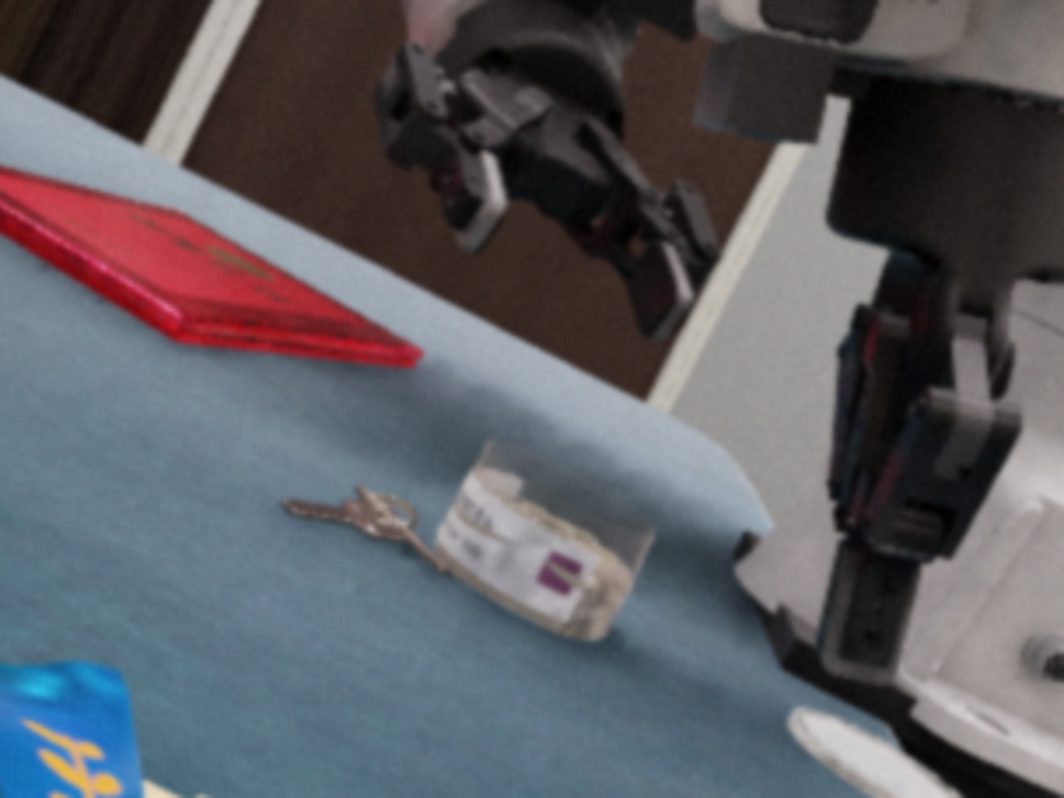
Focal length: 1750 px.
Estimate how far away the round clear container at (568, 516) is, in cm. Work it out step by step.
Actual size ≈ 5.7 cm
Edge pixels: (456, 497), (631, 584)
Size in pixels = √((631 − 456)² + (584 − 497)²) = 195 px
Distance = focal length × actual size / size in pixels = 1750 × 5.7 / 195 = 51.2 cm
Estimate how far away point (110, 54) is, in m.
1.496
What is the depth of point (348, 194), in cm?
161.1
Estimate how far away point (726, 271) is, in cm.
164.4
